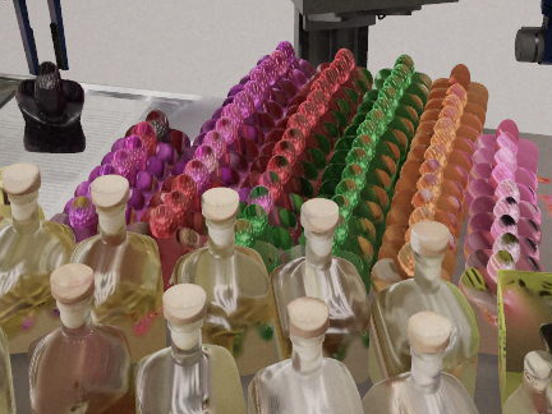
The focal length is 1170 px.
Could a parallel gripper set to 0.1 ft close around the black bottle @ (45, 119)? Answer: no
